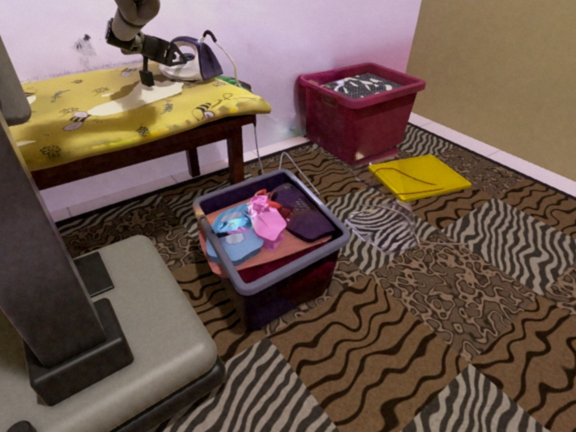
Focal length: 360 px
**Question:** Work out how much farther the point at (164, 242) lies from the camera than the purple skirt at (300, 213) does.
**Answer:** approx. 0.21 meters

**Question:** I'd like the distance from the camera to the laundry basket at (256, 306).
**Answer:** approx. 0.93 meters

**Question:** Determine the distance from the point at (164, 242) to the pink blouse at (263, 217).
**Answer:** approx. 0.47 meters

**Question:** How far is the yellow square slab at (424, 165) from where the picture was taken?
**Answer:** approx. 1.74 meters

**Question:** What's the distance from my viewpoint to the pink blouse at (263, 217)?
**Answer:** approx. 1.01 meters

